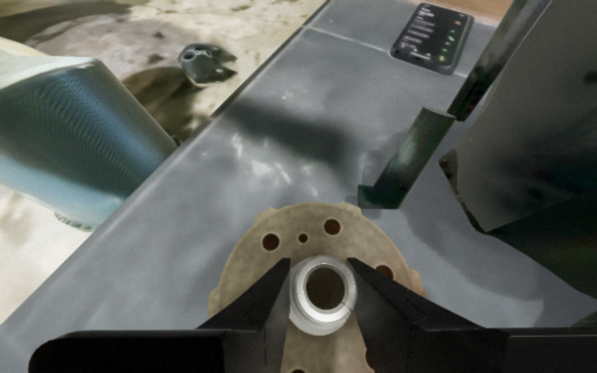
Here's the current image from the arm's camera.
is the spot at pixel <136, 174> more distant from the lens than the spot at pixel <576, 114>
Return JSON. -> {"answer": true}
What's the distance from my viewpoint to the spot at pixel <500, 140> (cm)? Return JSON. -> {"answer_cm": 10.5}
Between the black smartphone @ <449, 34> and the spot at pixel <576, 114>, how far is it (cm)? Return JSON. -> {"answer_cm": 29.3}
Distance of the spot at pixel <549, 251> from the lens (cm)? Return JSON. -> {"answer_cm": 9.6}
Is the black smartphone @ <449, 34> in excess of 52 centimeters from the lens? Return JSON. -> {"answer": false}
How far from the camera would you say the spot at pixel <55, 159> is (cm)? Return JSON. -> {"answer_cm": 19.7}
